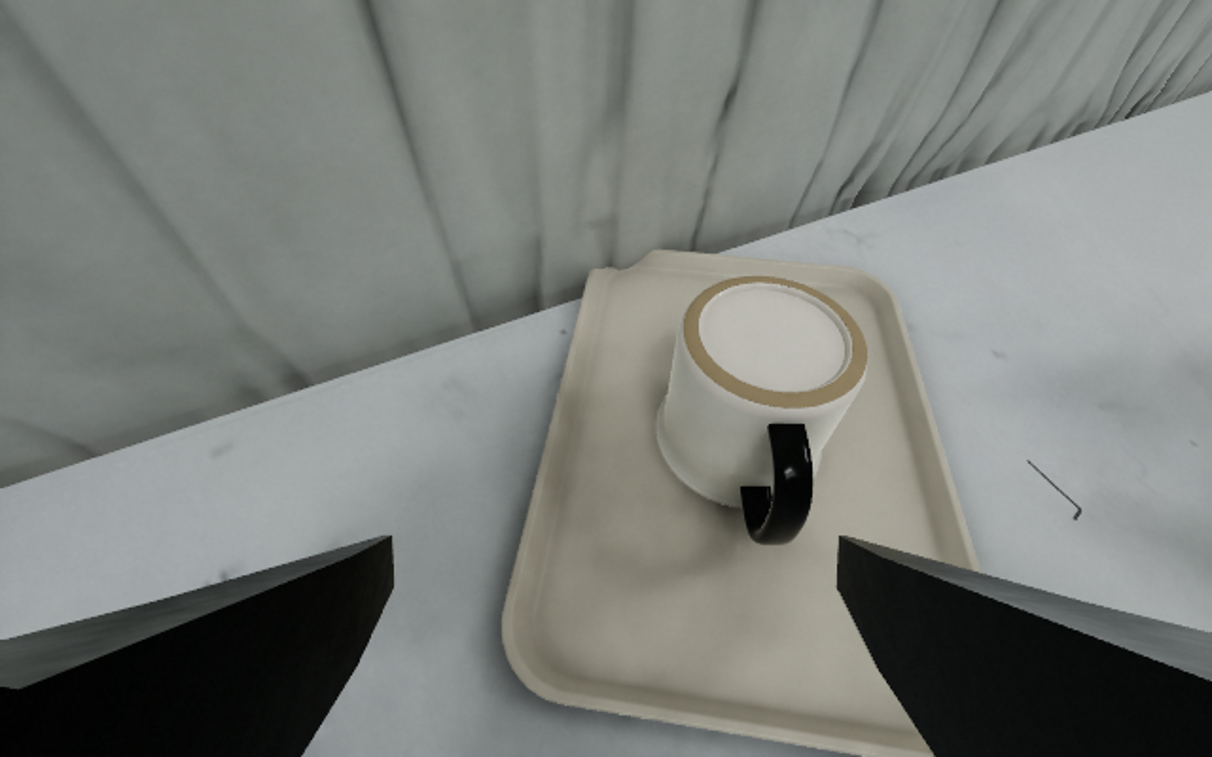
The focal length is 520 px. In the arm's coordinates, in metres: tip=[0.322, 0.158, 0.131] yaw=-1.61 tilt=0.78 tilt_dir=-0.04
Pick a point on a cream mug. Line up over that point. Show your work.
Cream mug: pixel (767, 352)
Where the gripper would land: (609, 678)
Offset right in the picture ≈ 0.059 m
Offset up in the picture ≈ 0.097 m
Picture right, in the arm's axes = (cos(yaw), sin(yaw)) = (cos(-1.61), sin(-1.61)) = (-0.039, -0.999)
Picture up, in the arm's axes = (-sin(yaw), cos(yaw)) = (0.999, -0.039)
Move = offset right * picture right + offset up * picture up = 0.059 * (-0.039, -0.999) + 0.097 * (0.999, -0.039) = (0.095, -0.063) m
Target = tip + move = (0.322, 0.158) + (0.095, -0.063) = (0.417, 0.095) m
Distance to move = sqrt(0.095^2 + (-0.063)^2) = 0.114 m
Lined up already (within 0.02 m)? 0.114 >= 0.02, so no
